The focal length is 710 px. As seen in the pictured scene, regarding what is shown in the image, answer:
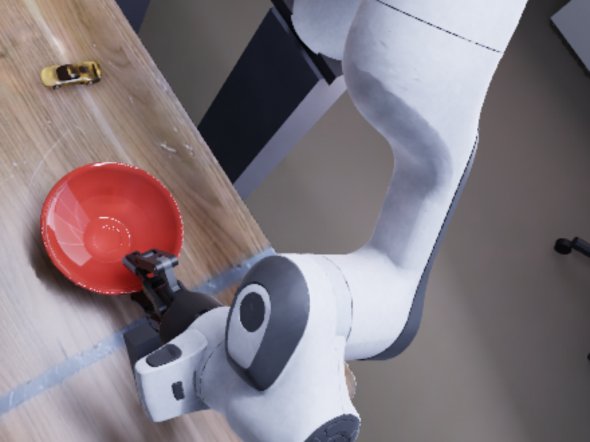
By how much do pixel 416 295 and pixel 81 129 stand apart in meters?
0.500

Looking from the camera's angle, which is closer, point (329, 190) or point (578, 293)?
point (329, 190)

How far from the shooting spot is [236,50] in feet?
7.022

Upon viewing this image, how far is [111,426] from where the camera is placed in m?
0.787

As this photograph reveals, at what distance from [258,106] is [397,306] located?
701mm

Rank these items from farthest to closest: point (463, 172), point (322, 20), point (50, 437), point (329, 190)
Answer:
point (329, 190) → point (322, 20) → point (50, 437) → point (463, 172)

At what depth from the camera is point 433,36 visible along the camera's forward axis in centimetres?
46.9

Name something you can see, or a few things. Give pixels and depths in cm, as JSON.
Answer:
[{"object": "yellow toy car", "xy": [87, 78], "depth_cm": 91.3}, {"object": "red bowl", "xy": [85, 235], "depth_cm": 84.6}]

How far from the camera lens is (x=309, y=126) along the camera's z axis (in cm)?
136.9

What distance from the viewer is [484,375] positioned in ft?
6.837

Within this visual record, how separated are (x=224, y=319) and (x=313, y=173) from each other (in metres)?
1.453

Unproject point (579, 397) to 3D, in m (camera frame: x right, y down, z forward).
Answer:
(0.875, 0.541, 2.200)

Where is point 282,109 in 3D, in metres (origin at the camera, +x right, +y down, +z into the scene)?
(-0.022, -0.191, 1.198)

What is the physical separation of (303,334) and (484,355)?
5.506ft

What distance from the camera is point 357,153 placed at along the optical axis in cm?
218.7

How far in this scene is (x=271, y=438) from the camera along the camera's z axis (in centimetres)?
56.8

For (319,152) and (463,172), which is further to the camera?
(319,152)

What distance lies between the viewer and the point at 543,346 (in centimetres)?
221.4
